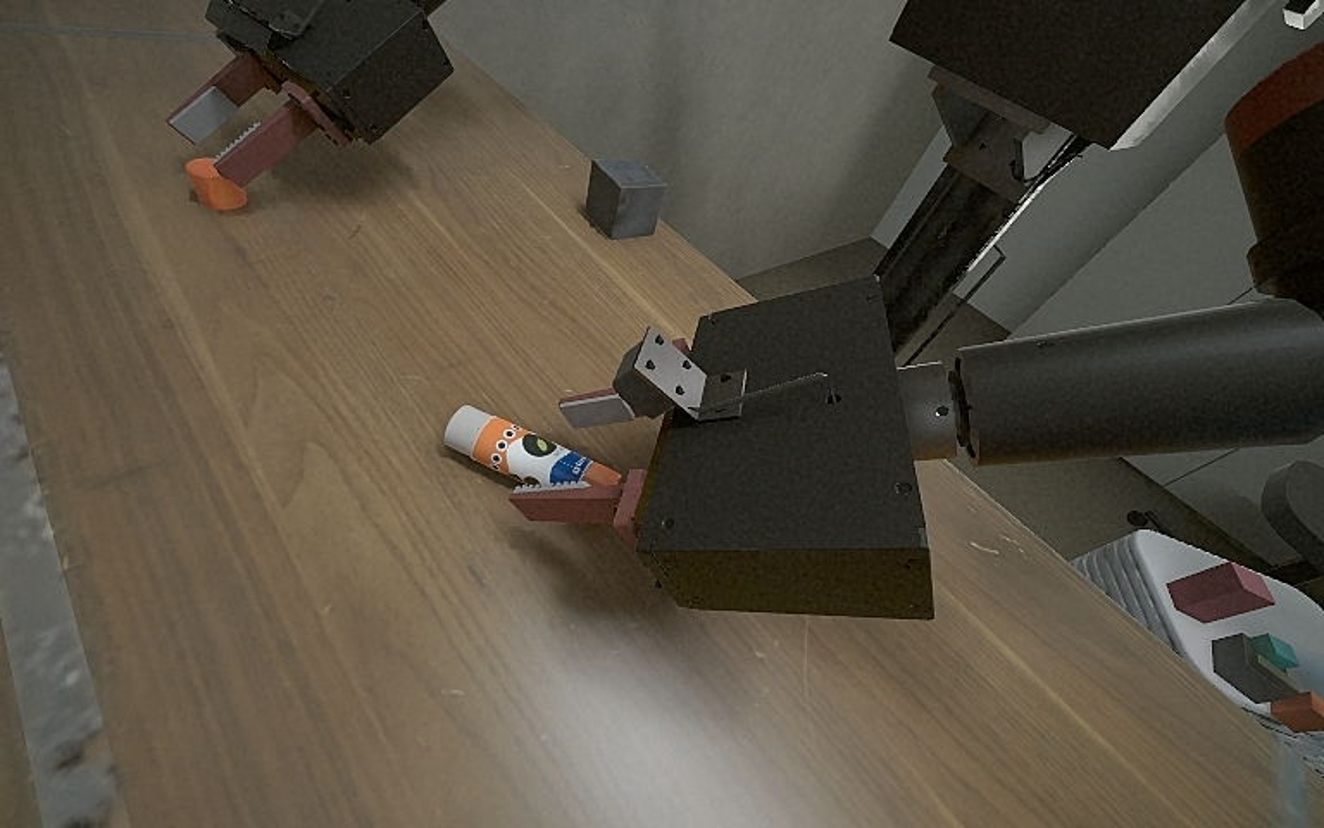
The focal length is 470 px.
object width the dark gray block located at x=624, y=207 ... 7.2 cm
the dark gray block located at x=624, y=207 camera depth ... 43.6 cm
